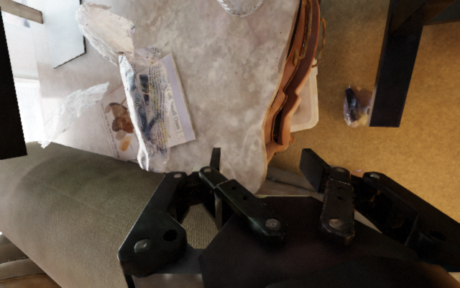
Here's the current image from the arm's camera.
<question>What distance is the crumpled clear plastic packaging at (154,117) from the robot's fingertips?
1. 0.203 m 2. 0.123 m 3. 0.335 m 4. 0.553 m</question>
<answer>1.</answer>
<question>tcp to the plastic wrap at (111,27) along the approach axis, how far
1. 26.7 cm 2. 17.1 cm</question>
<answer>2.</answer>
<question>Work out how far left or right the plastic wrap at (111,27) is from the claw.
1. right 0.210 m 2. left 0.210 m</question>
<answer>2.</answer>
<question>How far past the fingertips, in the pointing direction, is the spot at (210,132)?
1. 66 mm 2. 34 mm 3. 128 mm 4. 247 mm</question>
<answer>3.</answer>
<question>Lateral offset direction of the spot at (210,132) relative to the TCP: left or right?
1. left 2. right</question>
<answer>1.</answer>
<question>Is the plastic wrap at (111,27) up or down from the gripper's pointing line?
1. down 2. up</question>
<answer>2.</answer>
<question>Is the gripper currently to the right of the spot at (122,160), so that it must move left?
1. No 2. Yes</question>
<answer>2.</answer>
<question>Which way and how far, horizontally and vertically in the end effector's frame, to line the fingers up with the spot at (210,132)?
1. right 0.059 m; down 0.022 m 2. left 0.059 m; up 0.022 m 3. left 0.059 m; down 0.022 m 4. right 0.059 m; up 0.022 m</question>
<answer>3.</answer>
